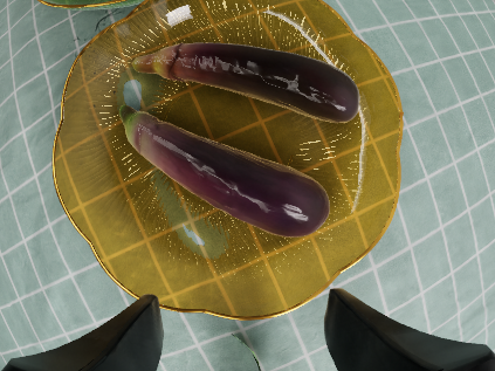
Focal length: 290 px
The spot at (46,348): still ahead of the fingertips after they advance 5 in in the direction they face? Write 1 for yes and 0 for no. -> 0
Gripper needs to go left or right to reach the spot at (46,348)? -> left
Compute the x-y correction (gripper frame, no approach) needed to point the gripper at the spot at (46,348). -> 7.5 in to the left; 4.7 in down
